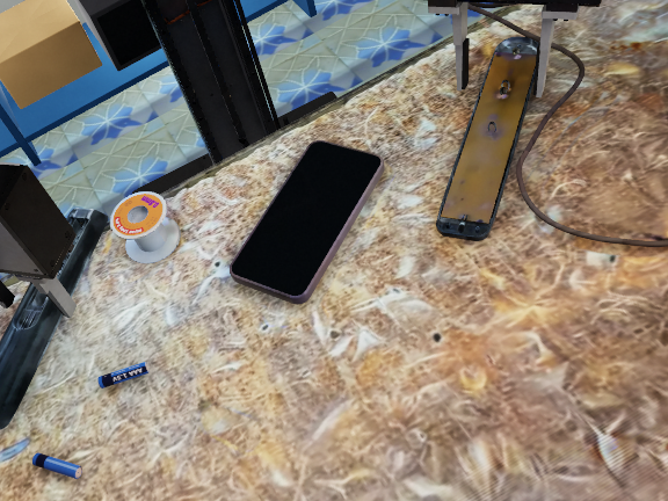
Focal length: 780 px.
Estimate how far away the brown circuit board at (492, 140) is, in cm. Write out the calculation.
Physical size ≈ 4.0 cm
Edge pixels: (468, 133), (511, 147)
Size in the image = sqrt((511 - 468)^2 + (147 - 133)^2) = 45 px
Depth = focal length * physical size / size in the image = 780 * 4.0 / 45 = 69.3 cm
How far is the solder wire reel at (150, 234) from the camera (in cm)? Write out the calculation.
Physical size ≈ 6.6 cm
Edge pixels: (126, 197), (166, 257)
Size in the image = sqrt((166 - 126)^2 + (257 - 197)^2) = 72 px
Depth = focal length * physical size / size in the image = 780 * 6.6 / 72 = 71.5 cm
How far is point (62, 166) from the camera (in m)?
2.401
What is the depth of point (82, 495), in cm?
59.7
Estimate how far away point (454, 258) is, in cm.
63.6
